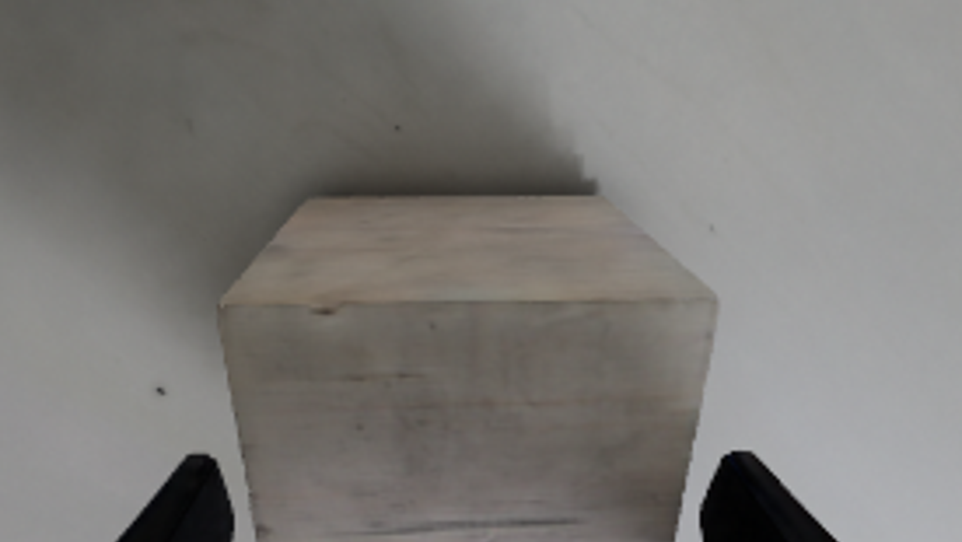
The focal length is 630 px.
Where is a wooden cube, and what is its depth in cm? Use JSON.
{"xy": [547, 354], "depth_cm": 10.2}
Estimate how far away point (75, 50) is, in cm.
15.4
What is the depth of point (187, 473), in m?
0.12
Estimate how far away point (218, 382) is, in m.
0.20
